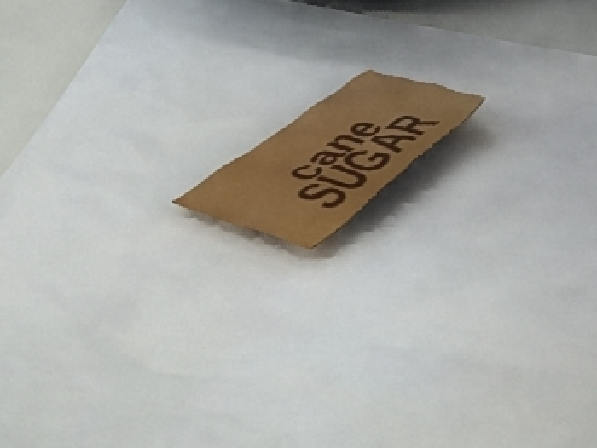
Between pixel (188, 28) and pixel (104, 445), the one that comes first in depth is pixel (104, 445).
The range from the camera to pixel (43, 379) is 67.6cm.
From the lens, the sugar packet at pixel (268, 179) is about 71.3cm away.
The distance from the camera to pixel (434, 258) is 69.0cm.
